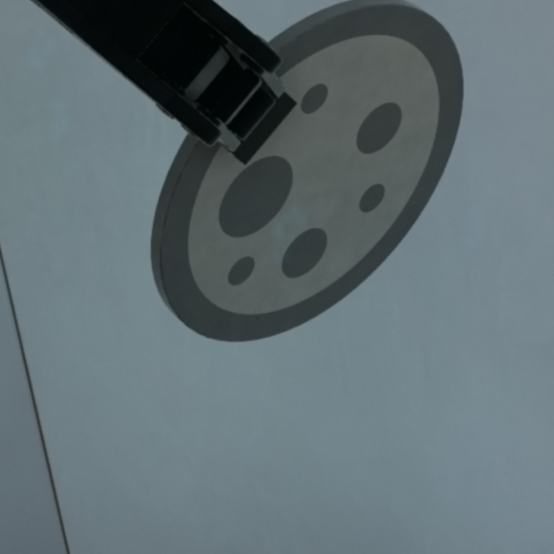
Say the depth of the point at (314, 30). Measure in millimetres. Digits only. 892
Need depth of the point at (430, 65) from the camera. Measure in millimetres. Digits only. 929
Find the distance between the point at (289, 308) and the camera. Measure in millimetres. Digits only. 946
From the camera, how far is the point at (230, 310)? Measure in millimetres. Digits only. 931
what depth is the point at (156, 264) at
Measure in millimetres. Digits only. 905
